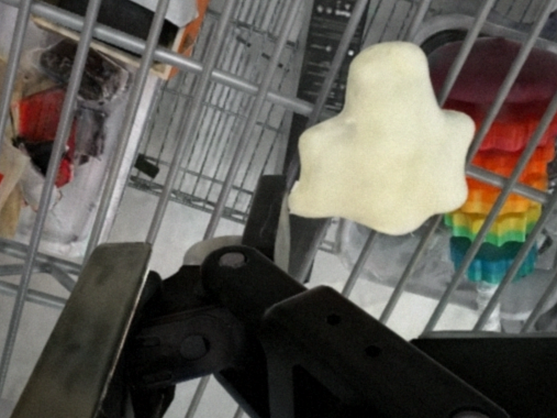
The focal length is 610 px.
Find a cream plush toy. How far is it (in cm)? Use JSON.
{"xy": [370, 180], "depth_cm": 19.4}
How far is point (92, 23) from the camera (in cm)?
20.0
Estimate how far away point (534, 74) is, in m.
0.577
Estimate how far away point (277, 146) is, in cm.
100.1
